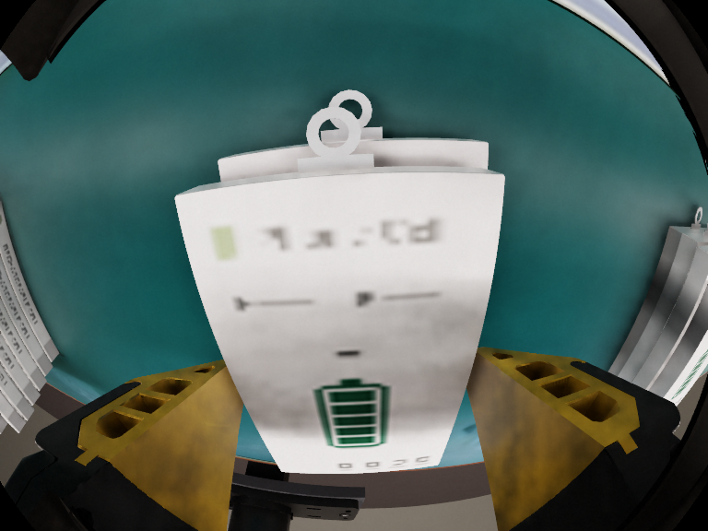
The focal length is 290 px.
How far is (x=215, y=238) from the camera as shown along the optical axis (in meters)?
0.062

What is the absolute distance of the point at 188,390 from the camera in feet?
0.202

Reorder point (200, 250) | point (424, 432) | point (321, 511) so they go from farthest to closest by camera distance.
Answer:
point (321, 511)
point (424, 432)
point (200, 250)

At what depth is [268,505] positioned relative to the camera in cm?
19.8

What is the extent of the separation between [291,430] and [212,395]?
0.039 meters

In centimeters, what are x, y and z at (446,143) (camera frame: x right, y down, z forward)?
(2.5, -3.3, 7.0)

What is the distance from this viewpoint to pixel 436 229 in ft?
0.205

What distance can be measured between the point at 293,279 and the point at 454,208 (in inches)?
1.60

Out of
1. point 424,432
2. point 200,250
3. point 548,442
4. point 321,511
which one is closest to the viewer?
point 548,442

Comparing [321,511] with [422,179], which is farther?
[321,511]

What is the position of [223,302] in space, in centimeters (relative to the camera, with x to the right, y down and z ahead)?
(-3.4, 1.0, 7.0)

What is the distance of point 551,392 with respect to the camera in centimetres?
5.6

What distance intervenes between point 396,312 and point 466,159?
0.152ft

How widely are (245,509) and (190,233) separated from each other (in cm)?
28.3

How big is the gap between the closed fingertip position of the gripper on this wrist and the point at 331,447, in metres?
0.041

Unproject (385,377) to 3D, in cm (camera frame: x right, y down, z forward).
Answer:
(1.0, 3.4, 8.2)

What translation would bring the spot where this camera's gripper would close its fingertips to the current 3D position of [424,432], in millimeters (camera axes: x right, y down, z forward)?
(29, 31, 7)

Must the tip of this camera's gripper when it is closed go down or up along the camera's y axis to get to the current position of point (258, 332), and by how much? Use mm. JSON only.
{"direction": "up", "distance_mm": 17}

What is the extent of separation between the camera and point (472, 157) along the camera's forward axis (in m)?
0.072

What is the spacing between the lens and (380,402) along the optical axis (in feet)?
0.286

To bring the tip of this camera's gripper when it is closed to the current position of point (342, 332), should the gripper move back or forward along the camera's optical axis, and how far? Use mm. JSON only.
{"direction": "back", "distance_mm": 16}

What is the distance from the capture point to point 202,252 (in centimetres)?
6.3

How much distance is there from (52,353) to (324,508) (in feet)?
0.932

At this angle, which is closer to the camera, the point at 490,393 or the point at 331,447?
the point at 490,393

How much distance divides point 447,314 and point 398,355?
0.018m

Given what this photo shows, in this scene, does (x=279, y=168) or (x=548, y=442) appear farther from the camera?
(x=279, y=168)

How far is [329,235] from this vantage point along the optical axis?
63 mm
